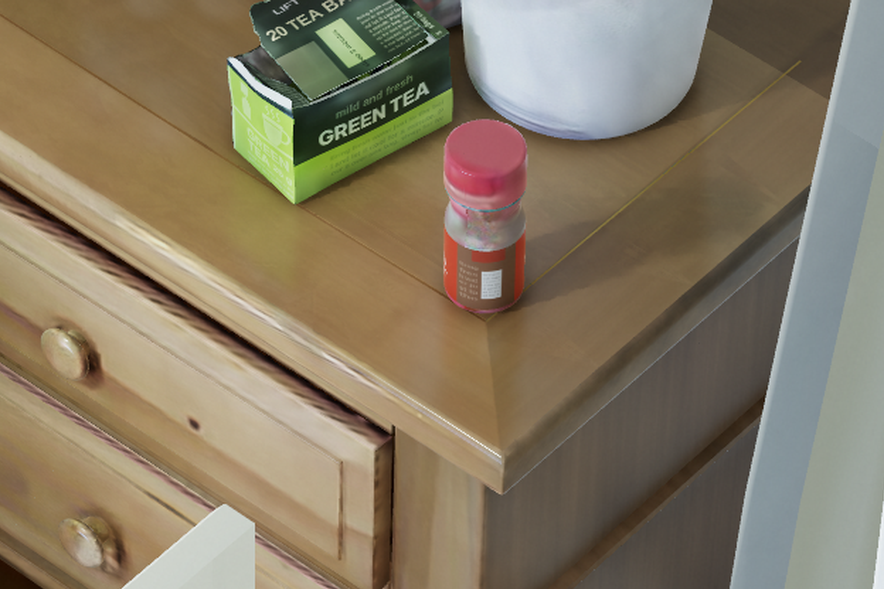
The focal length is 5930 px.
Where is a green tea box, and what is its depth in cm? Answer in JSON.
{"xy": [363, 109], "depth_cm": 394.7}
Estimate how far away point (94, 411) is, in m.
4.196
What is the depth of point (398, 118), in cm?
397.7
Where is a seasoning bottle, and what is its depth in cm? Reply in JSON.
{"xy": [490, 255], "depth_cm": 385.6}
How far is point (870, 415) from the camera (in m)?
3.055
